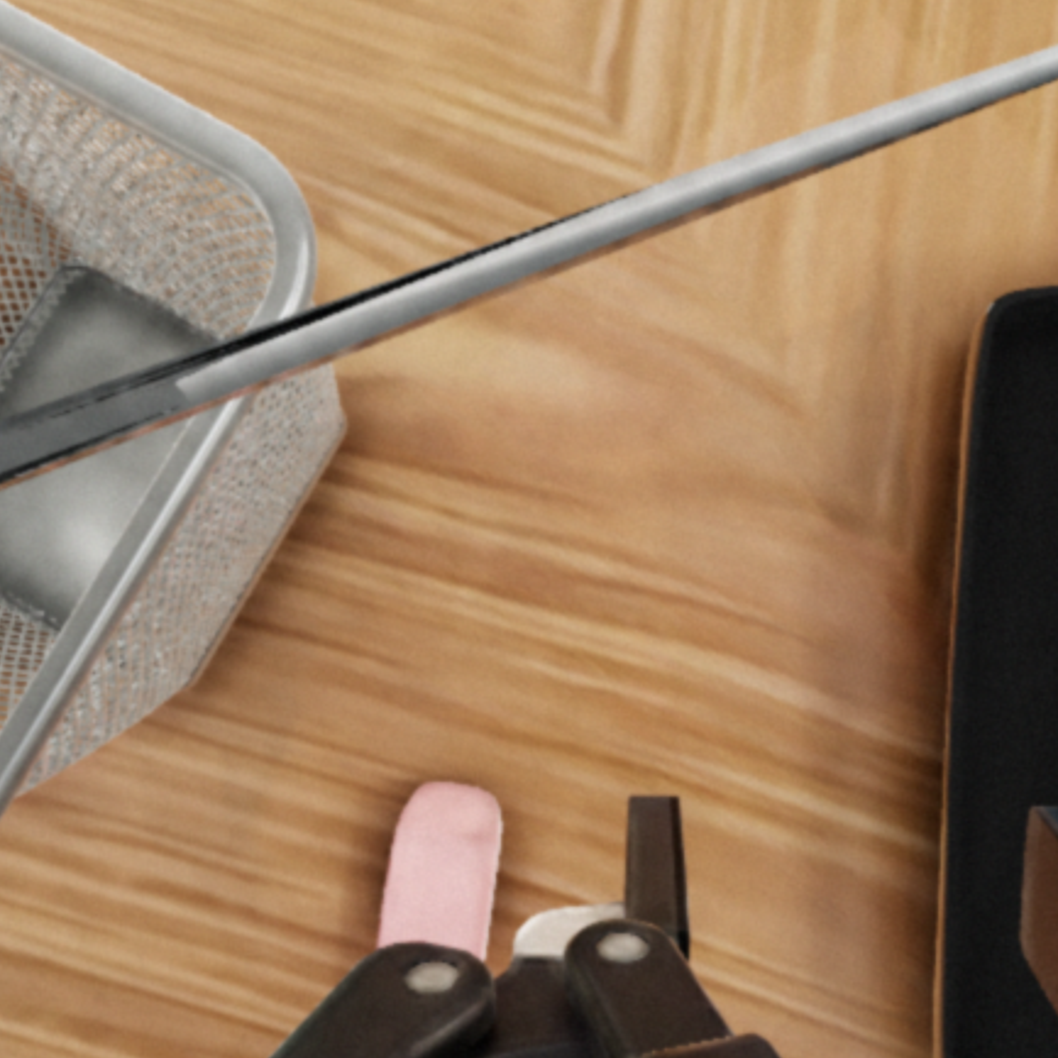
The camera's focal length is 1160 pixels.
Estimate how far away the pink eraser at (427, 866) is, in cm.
22.6
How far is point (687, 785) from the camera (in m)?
0.237
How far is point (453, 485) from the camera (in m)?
0.243
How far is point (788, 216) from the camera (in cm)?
24.9
